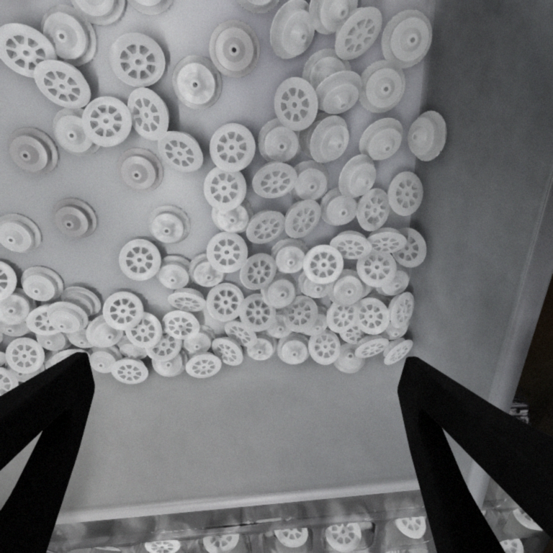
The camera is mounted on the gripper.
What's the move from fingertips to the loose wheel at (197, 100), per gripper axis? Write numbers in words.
Left three centimetres, then up five centimetres, then forward sixteen centimetres
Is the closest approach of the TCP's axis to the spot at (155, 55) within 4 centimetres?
No
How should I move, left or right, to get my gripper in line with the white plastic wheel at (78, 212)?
Left
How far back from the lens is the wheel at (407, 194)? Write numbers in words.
Twenty-six centimetres
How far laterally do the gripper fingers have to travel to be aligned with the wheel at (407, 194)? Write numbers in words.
Right ten centimetres
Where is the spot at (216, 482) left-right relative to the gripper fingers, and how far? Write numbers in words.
Left three centimetres
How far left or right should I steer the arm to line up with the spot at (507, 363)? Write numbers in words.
Right thirteen centimetres
